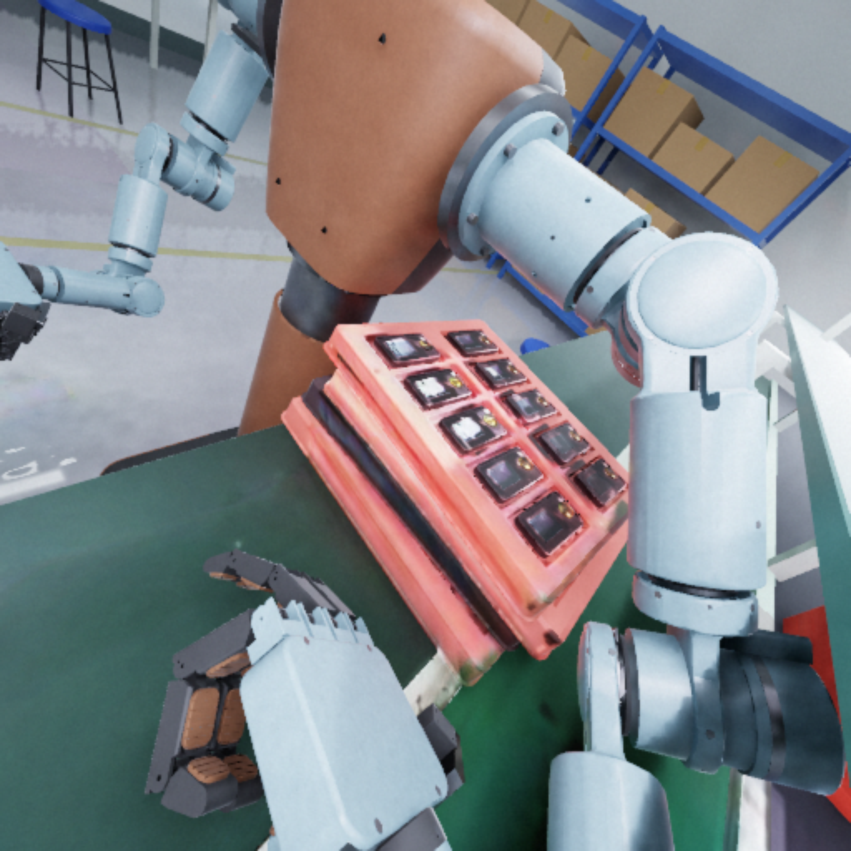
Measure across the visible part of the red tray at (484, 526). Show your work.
Real size ~ 38.2 cm
Edges: (411, 322), (586, 563)
Apparent size = sqrt((586 - 411)**2 + (563 - 322)**2) = 298 px
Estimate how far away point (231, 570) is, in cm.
31.5
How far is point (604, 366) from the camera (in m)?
1.274
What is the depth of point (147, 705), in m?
0.307
